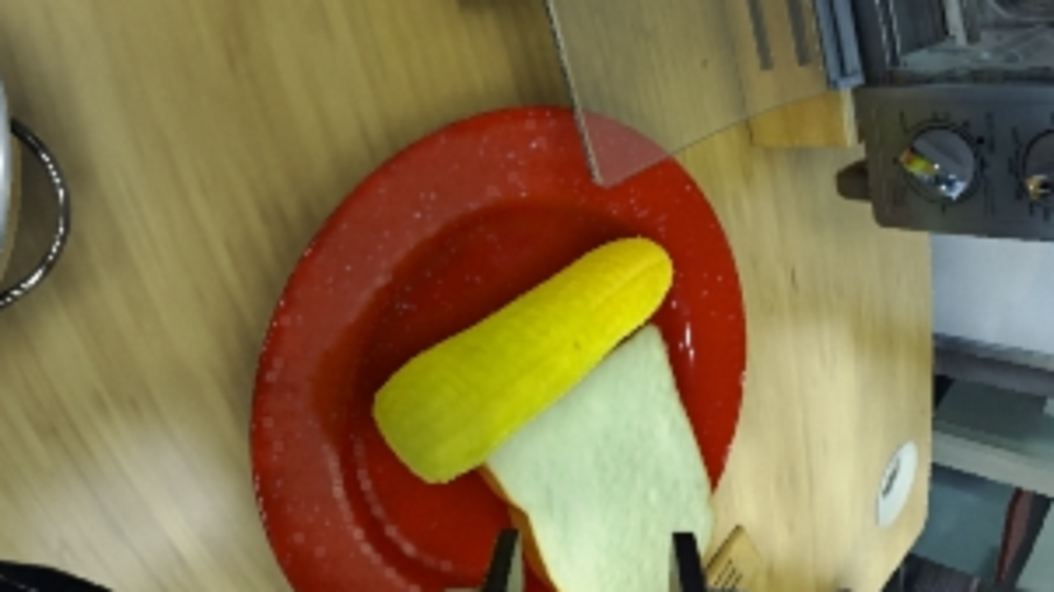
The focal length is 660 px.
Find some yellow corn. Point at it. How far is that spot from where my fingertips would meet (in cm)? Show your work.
Where the fingertips would meet: at (596, 558), depth ≈ 18.7 cm
Yellow corn: at (425, 422), depth ≈ 21.7 cm
Forward = object depth - fingertip depth = 21.7 - 18.7 = 3.0 cm
Right of the fingertips ≈ -5.8 cm
Down from the fingertips ≈ -3.7 cm
Straight-line distance = sqrt(forward^2 + right^2 + down^2) = sqrt(3.0^2 + (-5.8)^2 + (-3.7)^2) = 7.5 cm
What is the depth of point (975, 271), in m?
0.613
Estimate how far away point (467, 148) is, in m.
0.227
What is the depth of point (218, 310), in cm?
19.9
